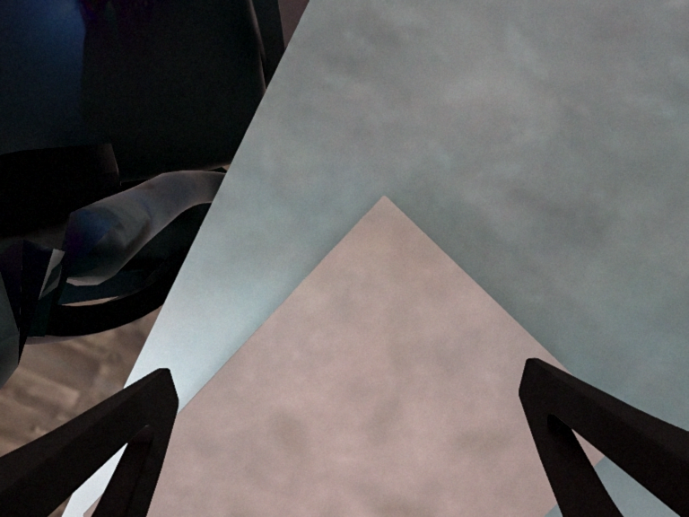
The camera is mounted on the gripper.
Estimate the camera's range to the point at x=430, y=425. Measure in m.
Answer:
0.186
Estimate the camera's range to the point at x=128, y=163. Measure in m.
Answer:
0.517
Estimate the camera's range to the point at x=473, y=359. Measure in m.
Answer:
0.185
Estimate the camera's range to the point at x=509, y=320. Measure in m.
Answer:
0.184
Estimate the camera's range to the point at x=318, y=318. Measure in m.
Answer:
0.183
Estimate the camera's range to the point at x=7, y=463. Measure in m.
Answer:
0.062
